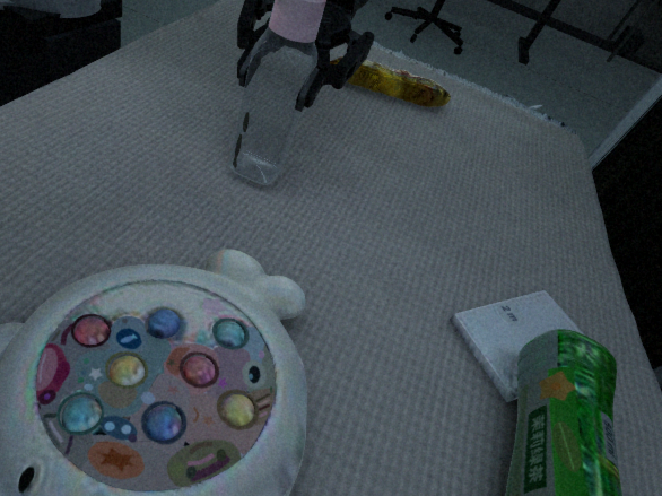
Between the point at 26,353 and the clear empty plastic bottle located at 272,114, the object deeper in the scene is the clear empty plastic bottle located at 272,114.
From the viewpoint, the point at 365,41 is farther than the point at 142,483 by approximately 26.1 cm.
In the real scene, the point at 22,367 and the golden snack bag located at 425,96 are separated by 73.5 cm, point to point.
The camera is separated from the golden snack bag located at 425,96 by 80.8 cm.
